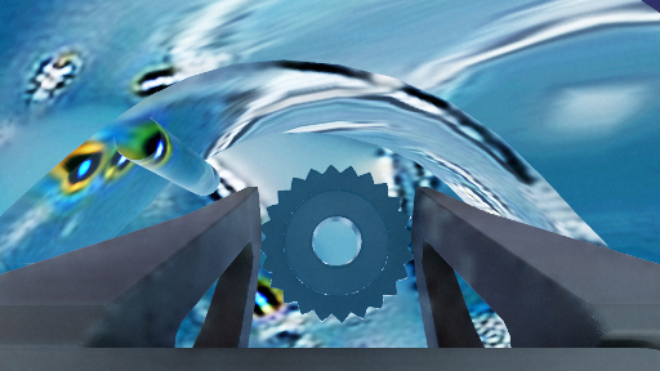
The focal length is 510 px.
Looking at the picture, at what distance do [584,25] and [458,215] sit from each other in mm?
76

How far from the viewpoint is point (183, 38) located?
14.7 cm

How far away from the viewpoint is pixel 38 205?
10.7 centimetres

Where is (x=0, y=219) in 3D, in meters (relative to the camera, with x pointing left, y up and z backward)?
(0.068, -0.007, -0.105)

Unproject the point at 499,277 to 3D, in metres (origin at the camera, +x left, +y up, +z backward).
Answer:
(-0.022, -0.012, -0.067)

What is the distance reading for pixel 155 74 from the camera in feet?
0.514

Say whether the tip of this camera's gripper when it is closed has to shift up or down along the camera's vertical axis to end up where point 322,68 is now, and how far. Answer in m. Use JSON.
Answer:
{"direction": "up", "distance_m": 0.031}

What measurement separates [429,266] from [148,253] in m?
0.065

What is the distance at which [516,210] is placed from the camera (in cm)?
11.8

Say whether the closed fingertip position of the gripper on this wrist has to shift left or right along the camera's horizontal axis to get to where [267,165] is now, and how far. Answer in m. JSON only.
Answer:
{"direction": "left", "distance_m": 0.021}

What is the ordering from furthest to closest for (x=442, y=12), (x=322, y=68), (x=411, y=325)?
(x=411, y=325), (x=442, y=12), (x=322, y=68)

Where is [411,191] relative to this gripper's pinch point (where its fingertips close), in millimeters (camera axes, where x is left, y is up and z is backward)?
(-23, 4, -33)

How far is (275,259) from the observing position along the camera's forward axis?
0.419ft

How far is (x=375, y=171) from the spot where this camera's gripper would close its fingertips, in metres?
0.038

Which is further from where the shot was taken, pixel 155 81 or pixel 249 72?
pixel 155 81

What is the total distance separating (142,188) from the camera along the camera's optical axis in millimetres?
138

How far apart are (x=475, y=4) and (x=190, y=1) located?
0.237 ft

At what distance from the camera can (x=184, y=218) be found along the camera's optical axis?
0.275ft

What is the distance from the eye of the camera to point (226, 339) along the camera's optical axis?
10.0 centimetres

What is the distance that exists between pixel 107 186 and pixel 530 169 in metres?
0.096

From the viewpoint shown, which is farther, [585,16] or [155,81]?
[155,81]

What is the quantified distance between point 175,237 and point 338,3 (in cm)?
8.1

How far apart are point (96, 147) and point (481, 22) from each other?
0.320ft

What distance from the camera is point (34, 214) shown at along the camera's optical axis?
108 mm

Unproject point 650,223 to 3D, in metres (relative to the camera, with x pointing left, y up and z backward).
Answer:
(-0.084, -0.010, -0.134)

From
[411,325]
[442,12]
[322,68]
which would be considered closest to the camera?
[322,68]
